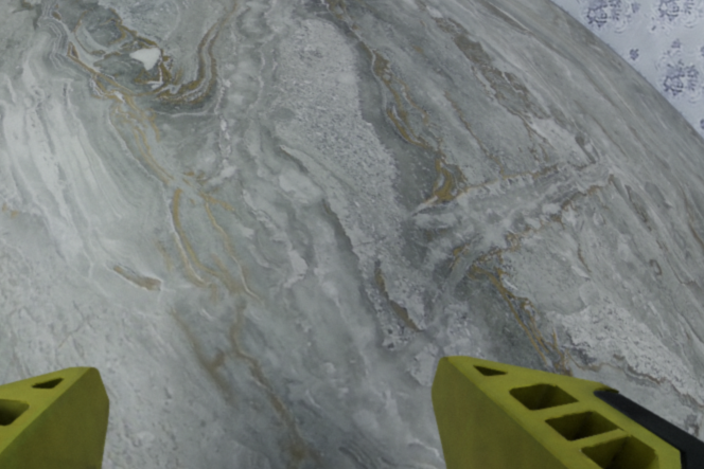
Operator: tool tip to the spot at (449, 1), in tool frame
(Unit: mm)
Robot: Move 159 millimeters to the right, 97 millimeters up and 329 millimeters forward.
Operator: How far does the camera sit from the spot at (154, 370) in mm?
Robot: I'd estimate 177 millimeters.
Operator: does the gripper need to shift left to line up with the spot at (154, 370)
(yes/no)
Robot: yes
